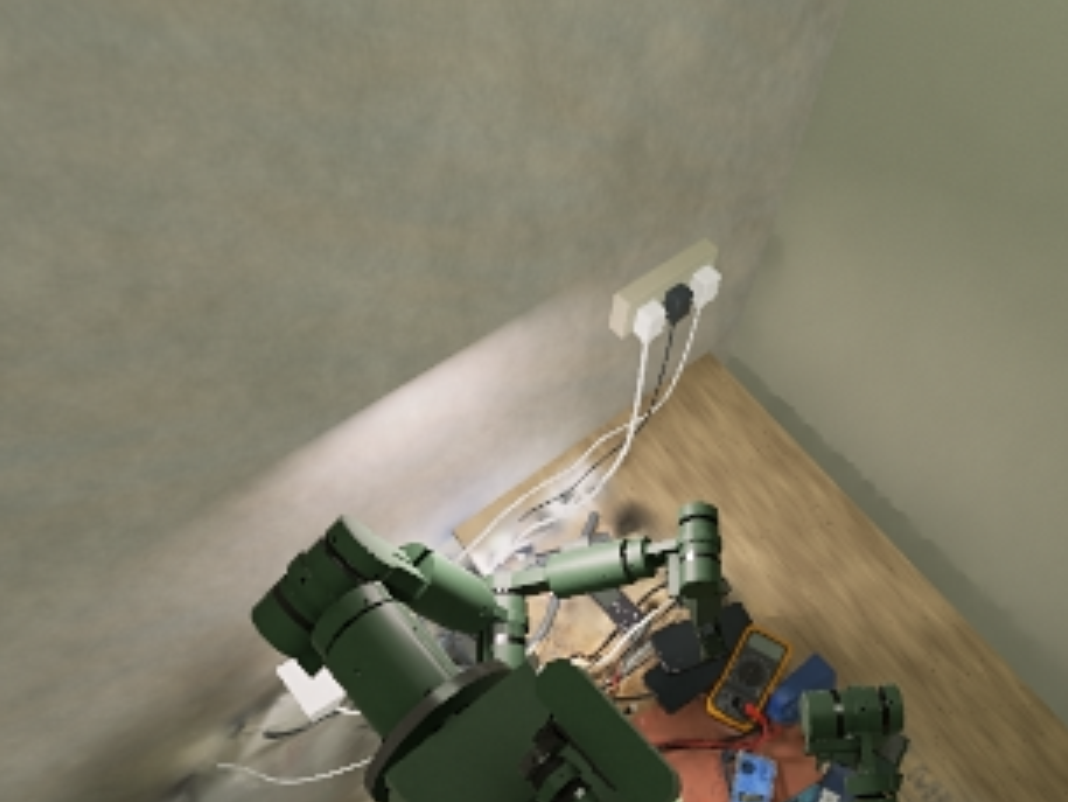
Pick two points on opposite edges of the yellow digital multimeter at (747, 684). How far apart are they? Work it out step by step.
Actual size ≈ 14.1 cm
Edge pixels: (727, 721), (773, 637)
Apparent size = √((773 − 727)² + (721 − 637)²) = 96 px
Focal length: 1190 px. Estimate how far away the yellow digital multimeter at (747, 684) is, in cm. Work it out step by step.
Distance = focal length × actual size ÷ apparent size = 1190 × 14.1 ÷ 96 = 174.8 cm
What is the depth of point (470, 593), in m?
1.498
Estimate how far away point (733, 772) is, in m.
1.756
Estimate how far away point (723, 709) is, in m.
1.781
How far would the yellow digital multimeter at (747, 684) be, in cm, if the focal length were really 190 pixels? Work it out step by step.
Distance = focal length × actual size ÷ apparent size = 190 × 14.1 ÷ 96 = 27.9 cm
